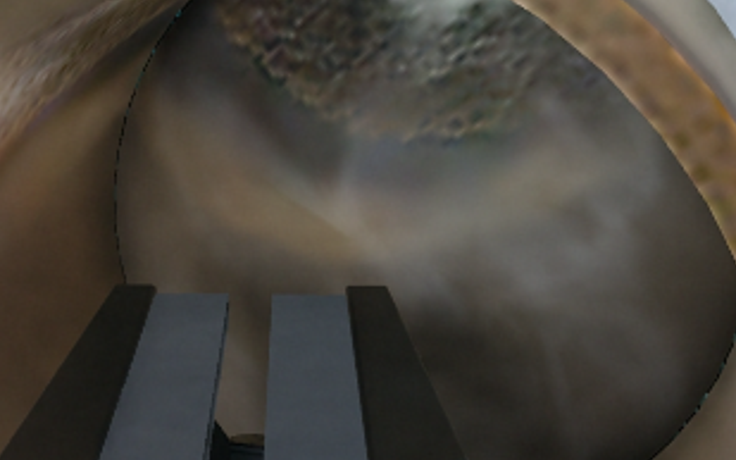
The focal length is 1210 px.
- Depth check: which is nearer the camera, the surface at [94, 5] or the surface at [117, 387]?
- The surface at [117, 387].
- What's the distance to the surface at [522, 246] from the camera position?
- 13.9 centimeters.
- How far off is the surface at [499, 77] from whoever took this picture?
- 13.8 centimeters.
